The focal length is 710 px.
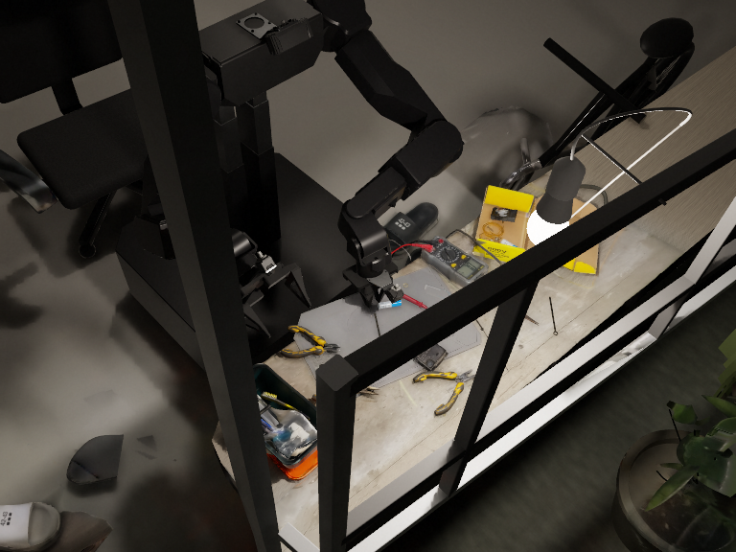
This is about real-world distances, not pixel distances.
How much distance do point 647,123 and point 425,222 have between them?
774mm

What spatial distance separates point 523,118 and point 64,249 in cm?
177.3

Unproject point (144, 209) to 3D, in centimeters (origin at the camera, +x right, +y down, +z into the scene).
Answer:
(-49.7, -14.8, 156.8)

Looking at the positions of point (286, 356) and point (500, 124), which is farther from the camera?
point (500, 124)

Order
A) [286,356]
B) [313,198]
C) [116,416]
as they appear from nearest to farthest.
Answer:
[286,356] → [116,416] → [313,198]

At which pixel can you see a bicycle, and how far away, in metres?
[664,34], 2.127 metres

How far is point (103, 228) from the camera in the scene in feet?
7.736

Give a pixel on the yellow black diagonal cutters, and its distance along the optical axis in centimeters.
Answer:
[318,342], 145.5 centimeters

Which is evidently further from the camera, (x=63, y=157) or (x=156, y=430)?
(x=63, y=157)

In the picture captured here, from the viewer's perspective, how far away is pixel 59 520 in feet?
5.735

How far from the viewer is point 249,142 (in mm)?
1753

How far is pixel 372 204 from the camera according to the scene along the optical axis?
4.617 feet

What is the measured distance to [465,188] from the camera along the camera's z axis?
2554 millimetres

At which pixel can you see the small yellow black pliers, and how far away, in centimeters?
(450,377), 142.2 centimeters

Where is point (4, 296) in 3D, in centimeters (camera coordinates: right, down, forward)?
(-111.9, 6.3, 217.2)

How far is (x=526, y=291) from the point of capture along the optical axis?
2.381ft

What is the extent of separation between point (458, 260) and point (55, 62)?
1.508 m

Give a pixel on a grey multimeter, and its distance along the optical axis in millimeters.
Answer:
(463, 275), 1548 millimeters

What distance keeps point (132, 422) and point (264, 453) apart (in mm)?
1191

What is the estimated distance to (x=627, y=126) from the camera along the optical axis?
1.955 metres

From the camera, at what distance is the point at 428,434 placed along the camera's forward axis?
136.2cm
